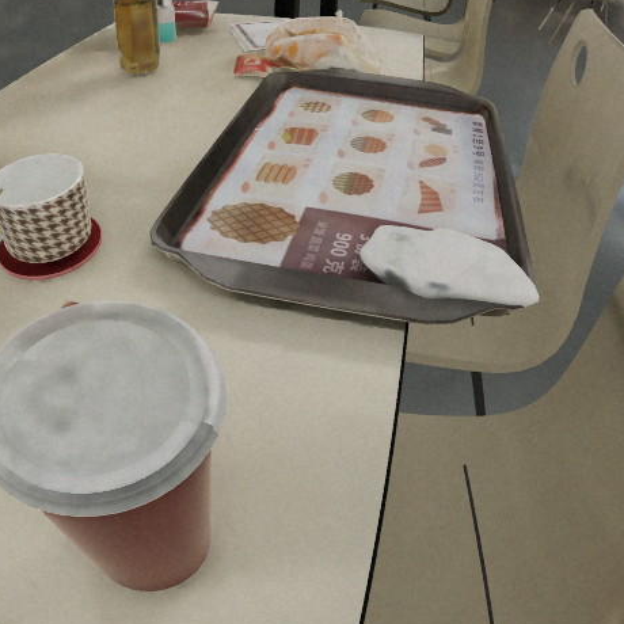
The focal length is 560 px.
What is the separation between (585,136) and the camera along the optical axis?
28.98 inches

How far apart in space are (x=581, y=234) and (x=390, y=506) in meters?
0.44

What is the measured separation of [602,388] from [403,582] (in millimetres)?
295

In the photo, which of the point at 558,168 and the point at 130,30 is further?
the point at 558,168

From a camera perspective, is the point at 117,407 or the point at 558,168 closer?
the point at 117,407

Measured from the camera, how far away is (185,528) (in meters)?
0.20

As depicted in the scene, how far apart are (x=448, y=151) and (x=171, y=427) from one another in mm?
484

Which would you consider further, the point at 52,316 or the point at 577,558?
the point at 577,558

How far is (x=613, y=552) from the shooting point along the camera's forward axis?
0.50 m

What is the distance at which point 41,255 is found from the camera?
38.4 cm

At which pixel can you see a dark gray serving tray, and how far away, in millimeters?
(224,267), 383 millimeters

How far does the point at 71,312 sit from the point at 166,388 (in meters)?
0.05

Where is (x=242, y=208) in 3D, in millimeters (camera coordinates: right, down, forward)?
(-59, -88, 465)

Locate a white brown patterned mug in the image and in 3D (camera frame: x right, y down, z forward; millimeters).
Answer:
(45, 225), at (-192, -58, 367)

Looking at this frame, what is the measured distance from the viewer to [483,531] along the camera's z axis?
607 mm

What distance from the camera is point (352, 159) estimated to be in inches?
20.96

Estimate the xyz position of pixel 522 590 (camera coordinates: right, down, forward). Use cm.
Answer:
(23.8, 32.0, 55.3)

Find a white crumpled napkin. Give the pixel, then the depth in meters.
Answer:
[467,270], 0.368 meters

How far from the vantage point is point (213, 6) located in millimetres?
881

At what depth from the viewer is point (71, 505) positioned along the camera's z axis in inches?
5.73
